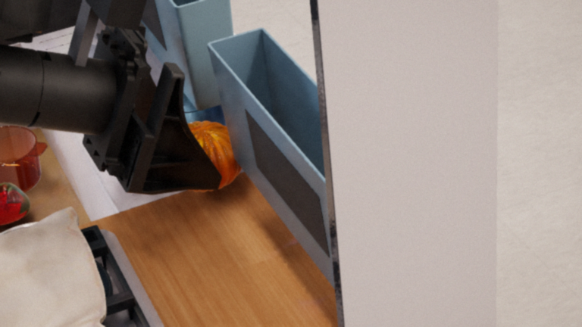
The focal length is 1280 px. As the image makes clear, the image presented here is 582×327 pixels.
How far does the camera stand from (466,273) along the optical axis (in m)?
0.700

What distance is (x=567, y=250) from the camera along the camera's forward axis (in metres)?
1.759

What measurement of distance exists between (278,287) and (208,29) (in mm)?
213

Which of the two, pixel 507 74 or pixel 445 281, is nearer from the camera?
pixel 445 281

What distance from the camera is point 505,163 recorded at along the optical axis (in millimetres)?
1940

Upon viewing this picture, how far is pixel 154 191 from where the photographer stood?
95.5 centimetres

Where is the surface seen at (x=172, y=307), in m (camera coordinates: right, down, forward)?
(-0.085, 0.104, 0.917)

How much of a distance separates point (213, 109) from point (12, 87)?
224mm

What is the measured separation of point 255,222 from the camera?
992mm

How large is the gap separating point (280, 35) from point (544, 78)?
493 millimetres

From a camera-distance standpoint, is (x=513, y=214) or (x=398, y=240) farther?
(x=513, y=214)

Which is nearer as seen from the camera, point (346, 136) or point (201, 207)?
point (346, 136)

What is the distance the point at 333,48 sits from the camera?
587mm

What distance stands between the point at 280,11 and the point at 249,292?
5.024 ft

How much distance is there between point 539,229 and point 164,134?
96.5cm

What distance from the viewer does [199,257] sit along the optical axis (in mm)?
962

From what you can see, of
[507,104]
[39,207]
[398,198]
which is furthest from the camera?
[507,104]

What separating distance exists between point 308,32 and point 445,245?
5.487 feet

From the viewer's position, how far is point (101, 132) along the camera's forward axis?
3.117 feet

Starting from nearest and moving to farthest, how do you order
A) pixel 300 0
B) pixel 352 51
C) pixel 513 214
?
pixel 352 51, pixel 513 214, pixel 300 0

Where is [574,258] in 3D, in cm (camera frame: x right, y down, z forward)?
(38.7, 13.0, 174.4)

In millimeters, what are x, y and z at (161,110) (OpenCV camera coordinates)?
(-94, -38, 922)

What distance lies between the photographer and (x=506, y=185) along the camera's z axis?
189.5 cm
